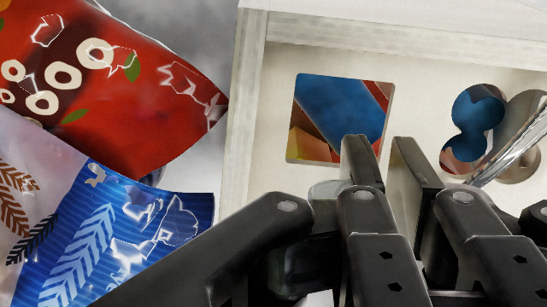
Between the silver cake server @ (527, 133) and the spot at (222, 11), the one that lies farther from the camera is the spot at (222, 11).
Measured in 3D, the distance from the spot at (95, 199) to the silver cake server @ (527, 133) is 19.8 centimeters.
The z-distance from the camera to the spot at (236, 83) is 17.8 centimeters.
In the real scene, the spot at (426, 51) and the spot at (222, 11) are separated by 16.2 centimeters, point to point.
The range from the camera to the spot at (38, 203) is 28.2 centimeters.
